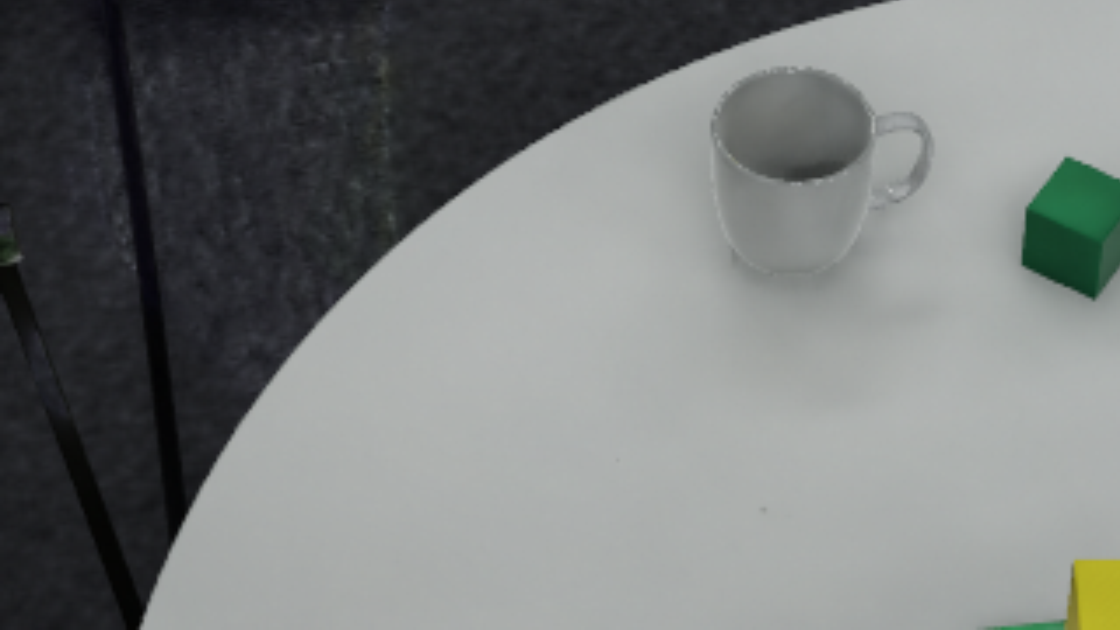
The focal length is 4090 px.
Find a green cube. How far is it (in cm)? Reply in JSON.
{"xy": [1055, 243], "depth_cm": 230.8}
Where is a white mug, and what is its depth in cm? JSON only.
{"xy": [782, 208], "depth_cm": 225.7}
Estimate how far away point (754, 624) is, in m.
2.15
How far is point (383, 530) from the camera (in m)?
2.18
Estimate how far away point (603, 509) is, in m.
2.20
